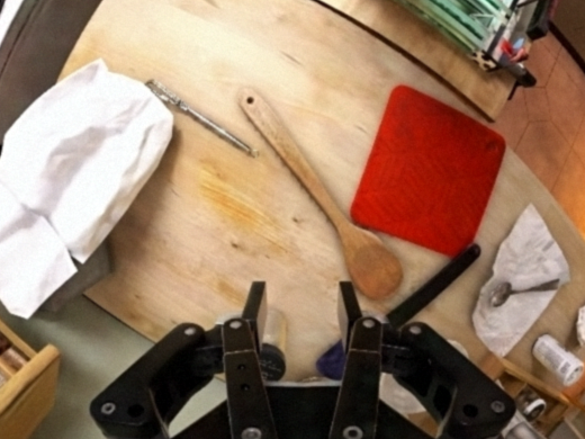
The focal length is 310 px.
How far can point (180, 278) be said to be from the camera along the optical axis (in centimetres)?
40.3

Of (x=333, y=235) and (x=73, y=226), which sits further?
(x=333, y=235)

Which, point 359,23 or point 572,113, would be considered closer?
point 359,23

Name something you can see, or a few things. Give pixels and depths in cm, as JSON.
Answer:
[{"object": "red trivet mat", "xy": [439, 209], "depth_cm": 37.8}, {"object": "wooden spoon", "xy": [369, 266], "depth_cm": 39.3}, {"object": "wooden spice rack", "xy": [20, 413], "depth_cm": 15.3}, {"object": "white napkin", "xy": [545, 261], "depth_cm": 39.3}, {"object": "white shaker canister", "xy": [556, 354], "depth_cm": 36.8}, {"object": "white cloth", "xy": [68, 150], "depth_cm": 25.8}]

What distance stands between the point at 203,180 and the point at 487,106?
1.443 feet

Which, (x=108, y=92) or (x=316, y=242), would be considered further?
(x=316, y=242)

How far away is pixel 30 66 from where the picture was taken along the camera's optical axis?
1.411 feet

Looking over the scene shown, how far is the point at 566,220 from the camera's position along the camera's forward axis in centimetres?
38.3

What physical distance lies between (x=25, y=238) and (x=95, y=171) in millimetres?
104

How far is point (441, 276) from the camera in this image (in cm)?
38.7

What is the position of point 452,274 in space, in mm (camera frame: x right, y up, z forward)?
(221, -74, 385)

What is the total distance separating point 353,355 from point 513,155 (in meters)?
0.428

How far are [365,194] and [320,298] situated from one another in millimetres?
151

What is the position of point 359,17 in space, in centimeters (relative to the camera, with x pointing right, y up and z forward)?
(9.5, 29.5, 38.0)

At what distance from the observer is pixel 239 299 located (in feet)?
1.339

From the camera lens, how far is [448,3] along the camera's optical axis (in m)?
0.337

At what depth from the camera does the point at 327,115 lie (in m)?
0.361

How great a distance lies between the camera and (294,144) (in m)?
0.362
